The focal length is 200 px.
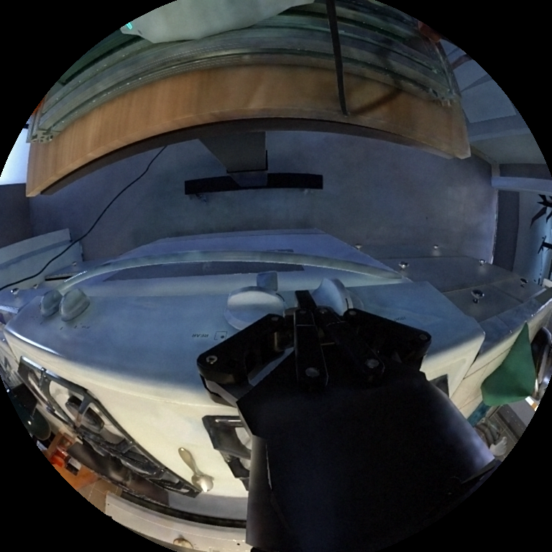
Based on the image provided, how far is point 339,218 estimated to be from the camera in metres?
0.984

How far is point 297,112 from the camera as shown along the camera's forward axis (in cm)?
13.3

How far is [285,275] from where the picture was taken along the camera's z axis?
1.005ft

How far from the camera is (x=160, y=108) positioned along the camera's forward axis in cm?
11.5

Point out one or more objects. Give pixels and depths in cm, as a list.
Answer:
- burner grate (154, 465): 19.5 cm

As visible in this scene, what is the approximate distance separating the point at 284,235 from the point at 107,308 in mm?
579

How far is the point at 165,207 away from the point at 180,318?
0.966 m

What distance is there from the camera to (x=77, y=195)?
81.1 cm

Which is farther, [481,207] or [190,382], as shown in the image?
[481,207]

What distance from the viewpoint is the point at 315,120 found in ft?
0.473

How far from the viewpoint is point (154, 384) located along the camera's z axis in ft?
0.392

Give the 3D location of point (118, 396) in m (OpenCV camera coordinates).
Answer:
(-0.158, 0.120, 0.132)

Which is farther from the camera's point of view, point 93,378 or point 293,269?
point 293,269

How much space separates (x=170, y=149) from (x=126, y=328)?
104.9cm

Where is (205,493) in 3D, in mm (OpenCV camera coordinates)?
(-194, 603, 298)

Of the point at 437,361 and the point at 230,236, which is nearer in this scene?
the point at 437,361

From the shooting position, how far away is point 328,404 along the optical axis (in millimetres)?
60

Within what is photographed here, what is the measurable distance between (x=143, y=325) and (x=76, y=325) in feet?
0.363
